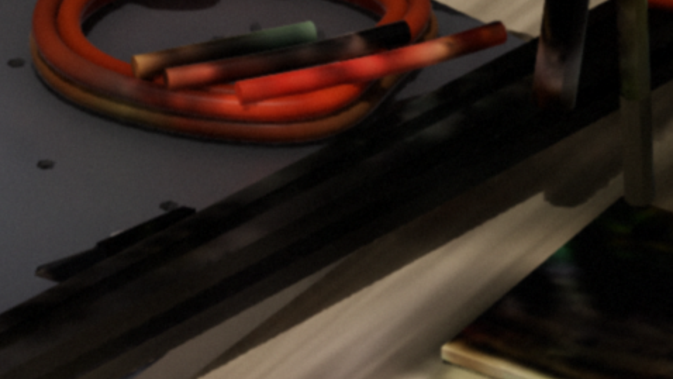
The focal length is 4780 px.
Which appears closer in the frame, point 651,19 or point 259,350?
point 259,350

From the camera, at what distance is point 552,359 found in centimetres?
117.9

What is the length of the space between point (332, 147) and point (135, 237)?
60 mm

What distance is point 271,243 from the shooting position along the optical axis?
1.182 meters

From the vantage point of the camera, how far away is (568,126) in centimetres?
125.5

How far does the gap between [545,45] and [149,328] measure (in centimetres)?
13.5

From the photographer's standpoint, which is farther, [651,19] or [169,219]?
[651,19]

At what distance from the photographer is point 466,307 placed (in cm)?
120.9

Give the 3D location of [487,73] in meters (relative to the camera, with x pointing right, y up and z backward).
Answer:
(0.039, 0.030, -1.247)

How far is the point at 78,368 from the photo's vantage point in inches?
45.37

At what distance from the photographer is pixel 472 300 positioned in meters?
1.212

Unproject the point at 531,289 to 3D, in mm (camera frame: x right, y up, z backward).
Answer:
(49, -25, -1207)

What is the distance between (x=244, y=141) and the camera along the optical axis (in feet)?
4.122

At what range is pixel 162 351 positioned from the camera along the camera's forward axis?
116.7cm

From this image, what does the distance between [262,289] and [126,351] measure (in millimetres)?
46

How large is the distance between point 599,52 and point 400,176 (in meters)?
0.077
